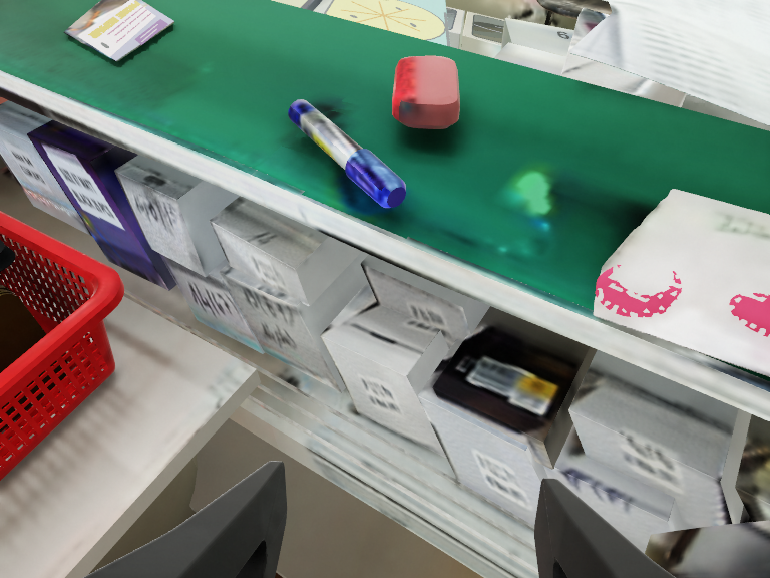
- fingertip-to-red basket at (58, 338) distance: 24.1cm
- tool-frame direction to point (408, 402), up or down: Down
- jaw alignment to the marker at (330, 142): Left by 4.3cm, then up by 4.4cm
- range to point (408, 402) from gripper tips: 25.4cm
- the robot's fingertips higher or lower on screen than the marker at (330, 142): Lower
